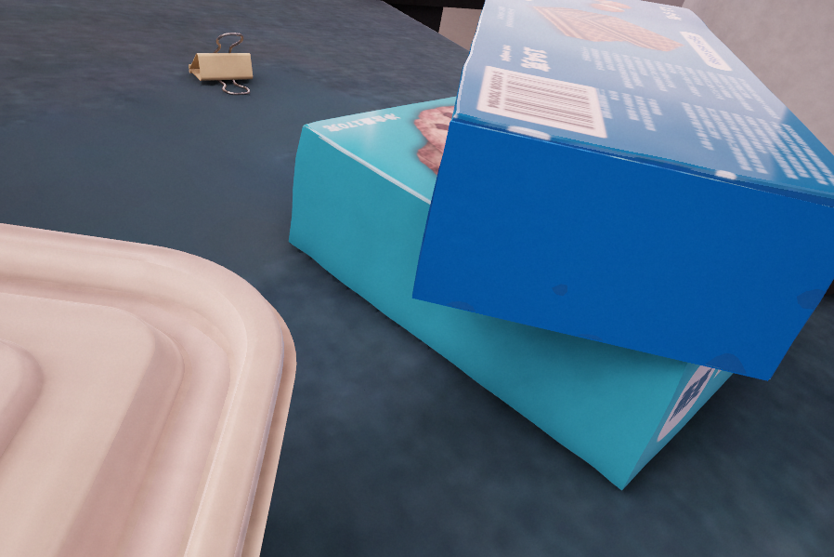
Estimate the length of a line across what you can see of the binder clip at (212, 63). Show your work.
True size ≈ 3.4 cm
Edge pixels: (191, 63), (251, 63)
Size in the image = 251 - 191 = 60 px
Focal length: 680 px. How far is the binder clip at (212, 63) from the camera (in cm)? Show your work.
Distance from the camera = focal length × true size / size in the image = 680 × 3.4 / 60 = 38.5 cm
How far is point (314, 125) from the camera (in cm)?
24.6
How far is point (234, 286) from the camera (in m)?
0.12
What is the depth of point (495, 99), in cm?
15.6
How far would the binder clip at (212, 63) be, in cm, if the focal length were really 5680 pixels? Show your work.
Distance from the camera = focal length × true size / size in the image = 5680 × 3.4 / 60 = 321.9 cm
